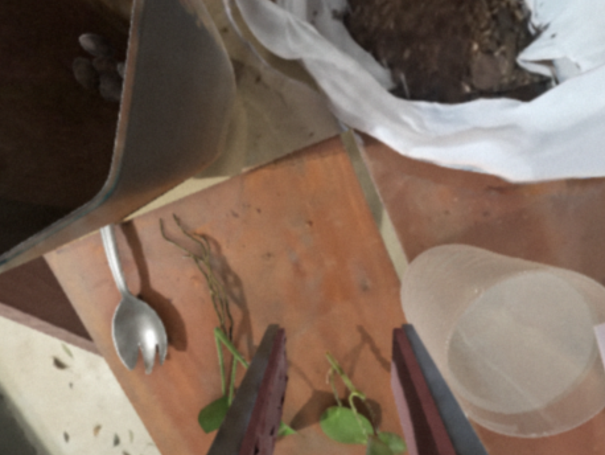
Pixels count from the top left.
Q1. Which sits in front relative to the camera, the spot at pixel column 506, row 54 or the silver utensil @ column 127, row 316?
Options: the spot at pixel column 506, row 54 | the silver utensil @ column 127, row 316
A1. the spot at pixel column 506, row 54

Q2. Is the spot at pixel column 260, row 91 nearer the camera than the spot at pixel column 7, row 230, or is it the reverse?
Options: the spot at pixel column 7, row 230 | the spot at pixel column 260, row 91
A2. the spot at pixel column 7, row 230

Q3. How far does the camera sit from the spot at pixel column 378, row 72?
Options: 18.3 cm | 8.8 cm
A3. 18.3 cm

